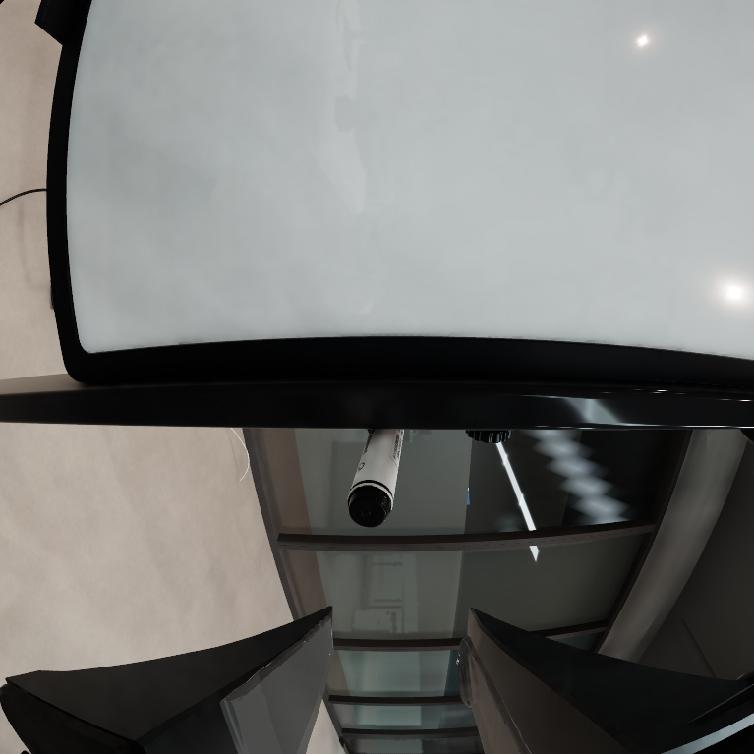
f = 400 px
jaw alignment to the marker pen seen at (366, 499): 0.4 in to the left; 1.1 in up
pixel (431, 122) side relative to gripper (left/right): right
pixel (182, 26) offset from fingertips: 4.1 in to the left; 9.6 in up; 0.9 in forward
gripper move toward pixel (578, 418): 3.1 in to the right; 2.0 in up; 2.7 in forward
